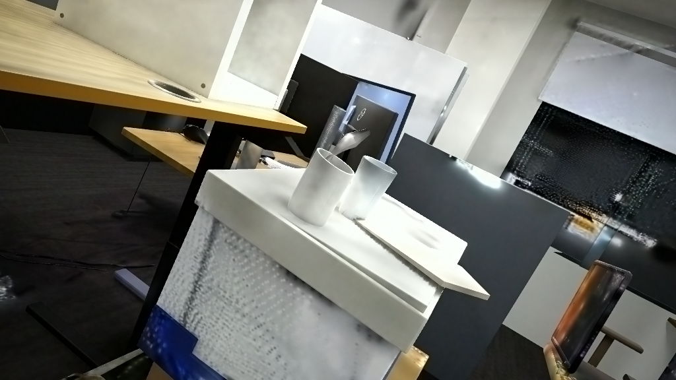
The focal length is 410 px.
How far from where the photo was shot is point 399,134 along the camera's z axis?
1.938m

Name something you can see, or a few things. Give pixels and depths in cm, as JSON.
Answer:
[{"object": "silver spoon", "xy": [344, 143], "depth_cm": 57.3}, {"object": "white mug", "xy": [323, 186], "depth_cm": 52.8}, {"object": "flat off-white slab", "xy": [402, 243], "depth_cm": 61.4}, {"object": "frosted cup", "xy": [377, 182], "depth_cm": 62.4}]

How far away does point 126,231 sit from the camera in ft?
7.300

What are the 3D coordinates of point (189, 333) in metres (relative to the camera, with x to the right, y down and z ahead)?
(-0.211, 0.204, 0.582)

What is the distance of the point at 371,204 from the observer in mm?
642

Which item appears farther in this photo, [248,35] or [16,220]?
[16,220]

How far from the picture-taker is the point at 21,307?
57.54 inches

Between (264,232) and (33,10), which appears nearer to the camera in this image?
(264,232)

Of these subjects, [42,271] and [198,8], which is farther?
[42,271]

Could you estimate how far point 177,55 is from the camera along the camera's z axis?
826mm

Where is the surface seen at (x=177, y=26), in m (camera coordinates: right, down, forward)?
(-0.319, -0.327, 0.817)

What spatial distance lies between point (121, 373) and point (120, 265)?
1.238 m

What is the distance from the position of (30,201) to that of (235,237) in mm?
2106

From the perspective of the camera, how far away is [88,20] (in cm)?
85.6

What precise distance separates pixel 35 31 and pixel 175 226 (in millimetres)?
642

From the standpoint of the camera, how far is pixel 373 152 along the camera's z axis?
113.5 centimetres

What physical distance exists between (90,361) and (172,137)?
82.9 cm

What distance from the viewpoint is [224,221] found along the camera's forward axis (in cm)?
54.2
